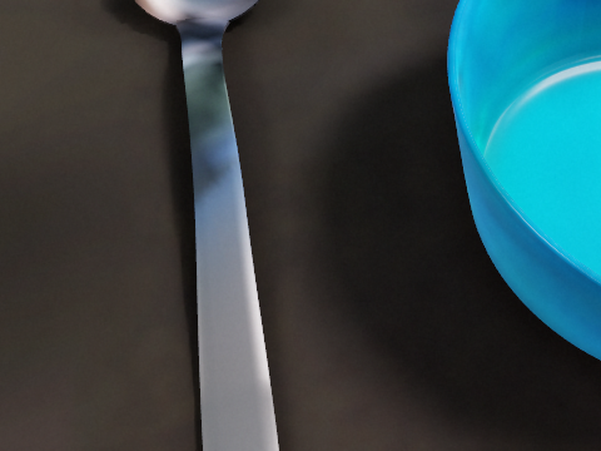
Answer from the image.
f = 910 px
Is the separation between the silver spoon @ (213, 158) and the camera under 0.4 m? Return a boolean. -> true
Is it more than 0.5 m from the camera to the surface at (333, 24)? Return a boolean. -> false
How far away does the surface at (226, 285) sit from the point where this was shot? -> Approximately 0.196 m.
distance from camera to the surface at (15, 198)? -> The surface at (15, 198) sits about 0.215 m away.
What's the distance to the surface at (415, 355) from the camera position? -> Roughly 0.195 m.
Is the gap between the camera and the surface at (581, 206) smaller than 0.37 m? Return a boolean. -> true
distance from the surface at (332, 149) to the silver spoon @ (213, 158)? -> It comes to 0.031 m.
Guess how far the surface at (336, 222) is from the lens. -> I'd say 0.212 m.
